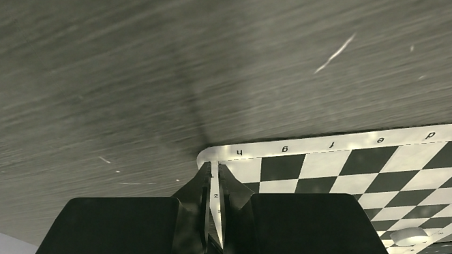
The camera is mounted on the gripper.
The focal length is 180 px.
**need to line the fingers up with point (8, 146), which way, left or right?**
left

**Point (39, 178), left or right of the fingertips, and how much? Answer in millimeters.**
left 168 mm

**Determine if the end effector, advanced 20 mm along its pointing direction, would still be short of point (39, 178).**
no

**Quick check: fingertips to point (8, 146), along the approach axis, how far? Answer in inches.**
0.5 in

